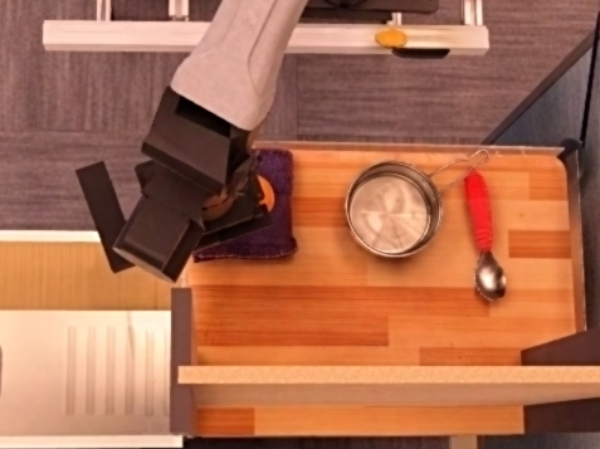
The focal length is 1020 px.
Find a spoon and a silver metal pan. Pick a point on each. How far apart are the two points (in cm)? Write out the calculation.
Spoon: pixel (492, 276), depth ≈ 103.9 cm
Silver metal pan: pixel (386, 214), depth ≈ 103.8 cm
Offset in the image plane ≈ 12.5 cm
Depth offset = 103.9 − 103.8 = 0.1 cm
Distance = √(offset in the image plane² + depth offset²) = √(12.5² + 0.1²) = 12.5 cm
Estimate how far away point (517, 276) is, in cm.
104.4
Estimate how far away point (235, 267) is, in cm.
101.8
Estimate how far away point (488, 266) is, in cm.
104.0
